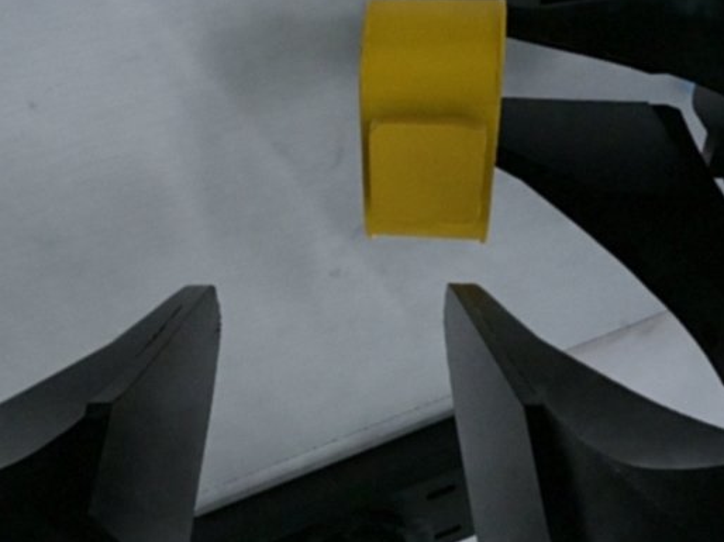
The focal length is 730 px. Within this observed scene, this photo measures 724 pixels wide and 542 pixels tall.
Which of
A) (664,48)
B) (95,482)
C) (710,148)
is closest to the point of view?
(95,482)

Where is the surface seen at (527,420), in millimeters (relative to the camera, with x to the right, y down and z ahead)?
(20, 18, 88)

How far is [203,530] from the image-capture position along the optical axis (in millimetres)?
354

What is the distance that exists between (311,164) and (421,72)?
0.315 feet

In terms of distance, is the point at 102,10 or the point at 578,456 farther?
the point at 102,10

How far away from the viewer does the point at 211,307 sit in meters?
0.15

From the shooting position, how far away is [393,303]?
0.31 m

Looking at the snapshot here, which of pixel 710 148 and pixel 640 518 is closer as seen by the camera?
pixel 640 518

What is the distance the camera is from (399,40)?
0.17 metres

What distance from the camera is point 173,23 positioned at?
0.21 meters

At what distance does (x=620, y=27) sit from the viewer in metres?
0.17

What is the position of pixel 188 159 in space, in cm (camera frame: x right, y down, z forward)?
(-5.7, -3.6, 24.0)

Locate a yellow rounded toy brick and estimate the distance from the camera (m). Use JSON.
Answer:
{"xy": [437, 109], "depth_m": 0.168}

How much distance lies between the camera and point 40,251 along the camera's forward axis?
0.24 m

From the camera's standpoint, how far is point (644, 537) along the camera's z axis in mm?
60

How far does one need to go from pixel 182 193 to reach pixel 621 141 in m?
0.14

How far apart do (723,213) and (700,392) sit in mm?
292

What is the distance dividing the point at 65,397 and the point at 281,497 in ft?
0.94
